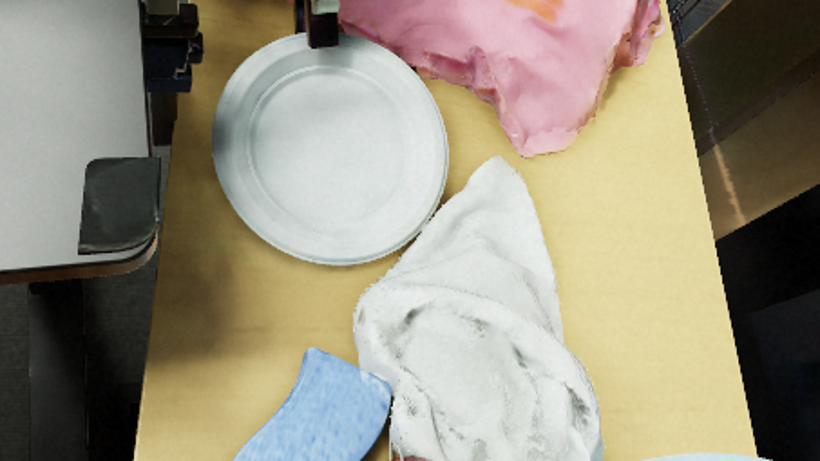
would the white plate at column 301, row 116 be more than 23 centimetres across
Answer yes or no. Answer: no
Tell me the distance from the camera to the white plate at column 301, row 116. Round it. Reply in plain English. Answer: It's roughly 56 centimetres from the lens.
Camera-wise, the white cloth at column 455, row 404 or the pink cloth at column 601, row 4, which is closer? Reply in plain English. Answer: The white cloth sits closer.
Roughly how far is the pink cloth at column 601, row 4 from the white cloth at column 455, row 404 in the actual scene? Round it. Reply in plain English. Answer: About 37 centimetres.
